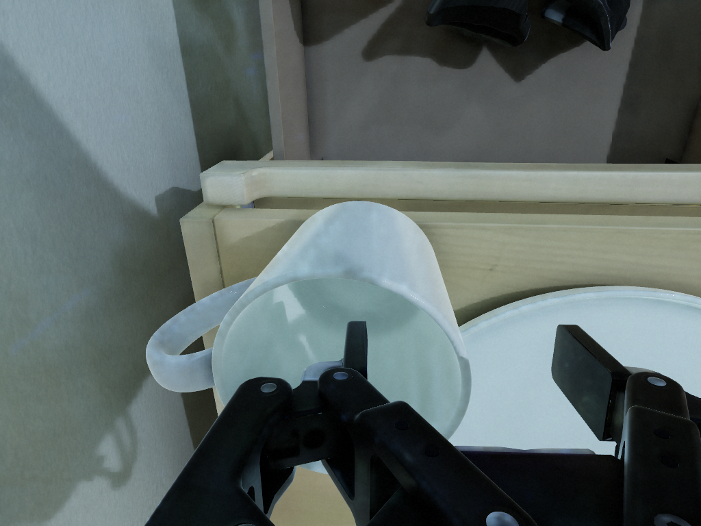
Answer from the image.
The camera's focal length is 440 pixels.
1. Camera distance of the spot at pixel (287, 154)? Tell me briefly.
Roughly 317 mm.
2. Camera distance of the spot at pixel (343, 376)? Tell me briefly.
Roughly 114 mm.
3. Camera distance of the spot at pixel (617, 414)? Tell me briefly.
Roughly 121 mm.
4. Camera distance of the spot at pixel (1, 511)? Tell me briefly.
Roughly 255 mm.
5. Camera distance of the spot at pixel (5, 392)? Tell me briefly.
Roughly 255 mm.
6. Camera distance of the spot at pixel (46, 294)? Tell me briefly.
Roughly 283 mm.
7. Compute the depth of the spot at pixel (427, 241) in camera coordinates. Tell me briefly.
Somewhere near 213 mm.
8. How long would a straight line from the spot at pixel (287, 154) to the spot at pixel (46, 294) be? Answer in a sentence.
I get 182 mm.
